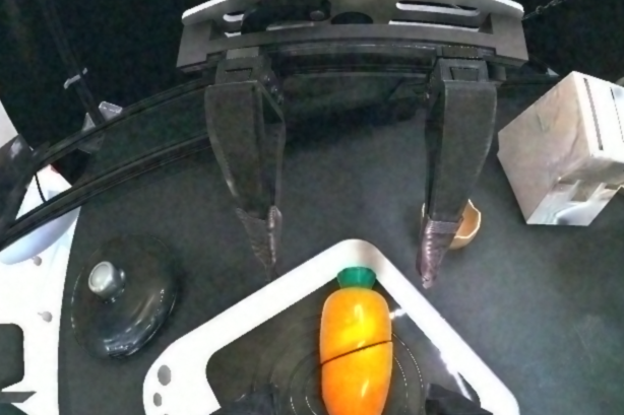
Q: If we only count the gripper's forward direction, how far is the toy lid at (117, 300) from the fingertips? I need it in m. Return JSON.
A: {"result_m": 0.076}
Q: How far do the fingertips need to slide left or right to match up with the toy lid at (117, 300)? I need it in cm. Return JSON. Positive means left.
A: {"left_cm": 18.0}
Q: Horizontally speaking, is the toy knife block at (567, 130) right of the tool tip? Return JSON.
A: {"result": true}
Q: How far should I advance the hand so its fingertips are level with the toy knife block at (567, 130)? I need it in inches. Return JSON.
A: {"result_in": 4.0}
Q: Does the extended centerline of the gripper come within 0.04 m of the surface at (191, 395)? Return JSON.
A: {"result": false}
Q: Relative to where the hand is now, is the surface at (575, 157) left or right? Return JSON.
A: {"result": "right"}
